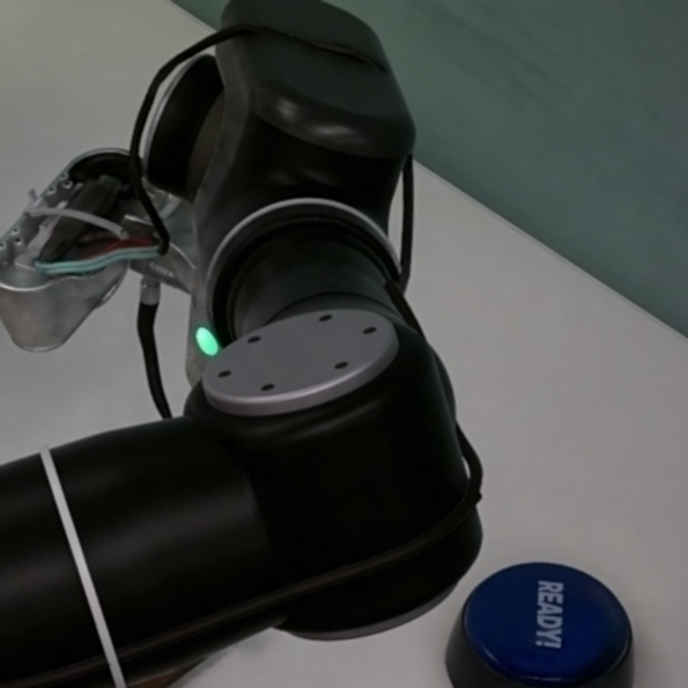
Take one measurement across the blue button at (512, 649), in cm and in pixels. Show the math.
Actual size ≈ 8.7 cm
Edges: (445, 649), (634, 649)
Size in pixels = 634 - 445 = 189 px
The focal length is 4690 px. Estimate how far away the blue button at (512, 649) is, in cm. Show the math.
Distance = focal length · actual size / size in pixels = 4690 · 8.7 / 189 = 215.9 cm
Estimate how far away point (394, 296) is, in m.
1.665
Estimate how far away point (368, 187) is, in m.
1.729
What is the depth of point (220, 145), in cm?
177.7
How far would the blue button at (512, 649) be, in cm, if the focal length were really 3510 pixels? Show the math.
Distance = focal length · actual size / size in pixels = 3510 · 8.7 / 189 = 161.6 cm
